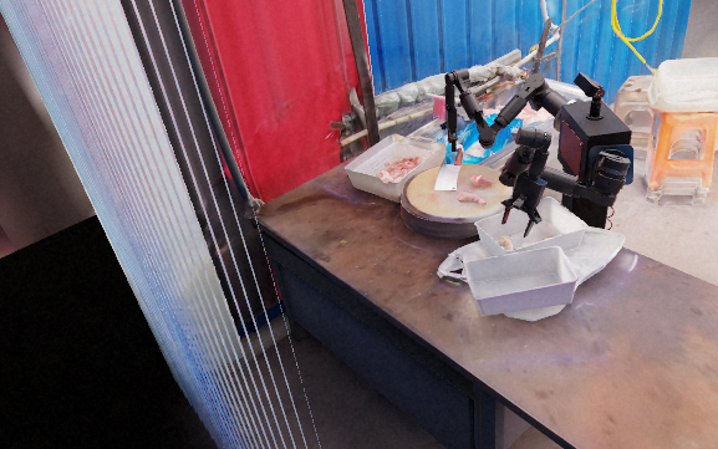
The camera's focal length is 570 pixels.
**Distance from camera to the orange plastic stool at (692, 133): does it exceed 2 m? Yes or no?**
yes

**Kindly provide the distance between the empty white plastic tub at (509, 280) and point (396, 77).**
~1.56 m

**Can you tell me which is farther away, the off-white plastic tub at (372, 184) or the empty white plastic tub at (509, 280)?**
the off-white plastic tub

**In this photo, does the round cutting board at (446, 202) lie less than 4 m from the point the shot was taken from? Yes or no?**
yes

